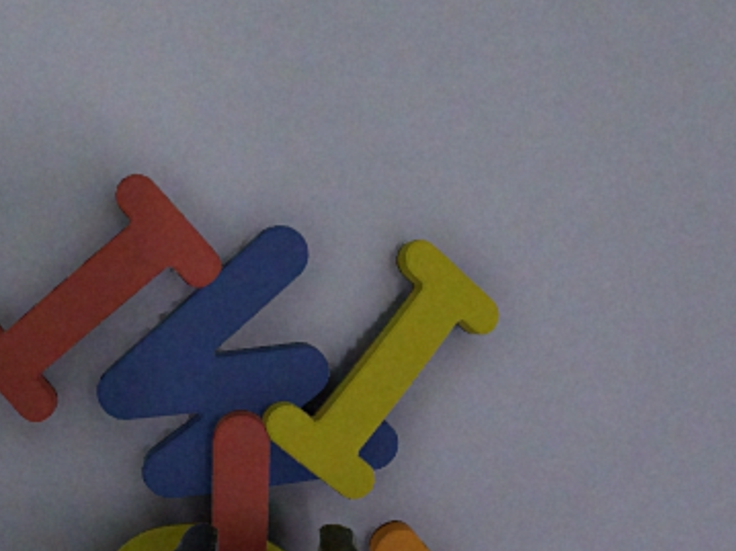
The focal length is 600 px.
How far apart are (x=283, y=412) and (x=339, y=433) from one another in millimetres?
10

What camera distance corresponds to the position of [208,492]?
9.7 cm

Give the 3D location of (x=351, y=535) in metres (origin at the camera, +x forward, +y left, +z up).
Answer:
(0.087, 0.001, -0.040)

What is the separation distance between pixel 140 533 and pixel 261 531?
0.02 metres

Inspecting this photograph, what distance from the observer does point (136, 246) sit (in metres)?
0.09

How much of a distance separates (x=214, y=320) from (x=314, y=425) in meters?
0.02

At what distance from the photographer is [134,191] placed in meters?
0.09

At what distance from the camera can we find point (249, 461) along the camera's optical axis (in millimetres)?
94

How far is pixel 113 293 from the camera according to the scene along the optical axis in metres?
0.09

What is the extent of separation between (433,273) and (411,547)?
5.3cm

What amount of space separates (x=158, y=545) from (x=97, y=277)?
5.0 cm

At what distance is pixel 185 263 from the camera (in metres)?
0.09

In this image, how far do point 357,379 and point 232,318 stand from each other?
2.3 cm

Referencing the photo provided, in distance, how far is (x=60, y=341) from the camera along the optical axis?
8.8 cm

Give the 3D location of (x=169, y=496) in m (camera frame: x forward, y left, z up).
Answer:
(0.095, 0.033, -0.039)

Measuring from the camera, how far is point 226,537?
0.09 meters

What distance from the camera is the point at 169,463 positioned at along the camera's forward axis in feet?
0.31

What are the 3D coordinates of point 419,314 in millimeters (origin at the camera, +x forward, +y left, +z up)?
(105, -9, -7)
